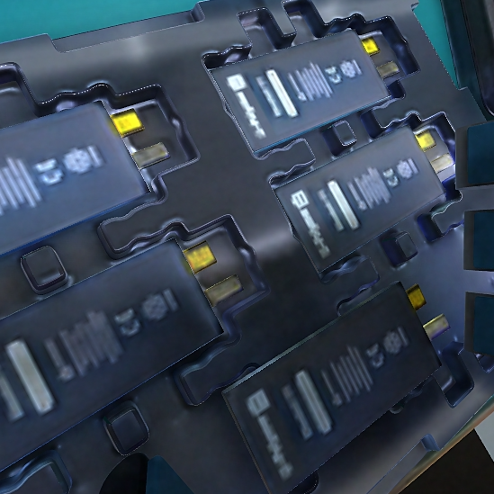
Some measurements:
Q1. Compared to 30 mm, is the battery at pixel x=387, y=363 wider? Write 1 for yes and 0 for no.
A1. 1

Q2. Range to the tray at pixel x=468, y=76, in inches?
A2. 10.4 in.

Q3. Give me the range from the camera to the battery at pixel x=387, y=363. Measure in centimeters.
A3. 17.2 cm.

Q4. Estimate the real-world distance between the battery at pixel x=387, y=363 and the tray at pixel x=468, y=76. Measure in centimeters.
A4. 20.7 cm.

